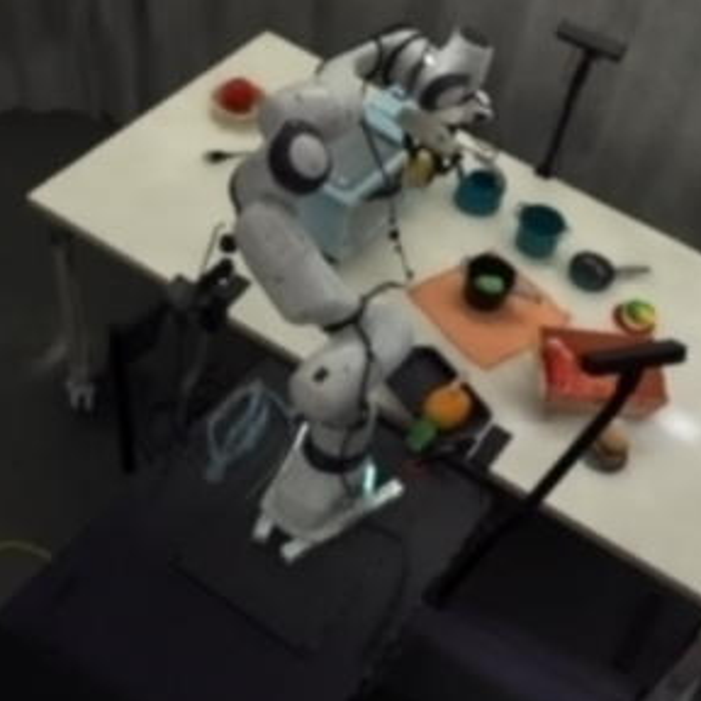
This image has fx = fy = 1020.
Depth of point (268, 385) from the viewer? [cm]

213 cm

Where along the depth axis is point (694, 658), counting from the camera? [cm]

209 cm

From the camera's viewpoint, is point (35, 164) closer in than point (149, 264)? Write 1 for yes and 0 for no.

0

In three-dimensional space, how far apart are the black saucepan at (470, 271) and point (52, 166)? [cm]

189 cm

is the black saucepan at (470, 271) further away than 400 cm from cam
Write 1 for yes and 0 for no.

0

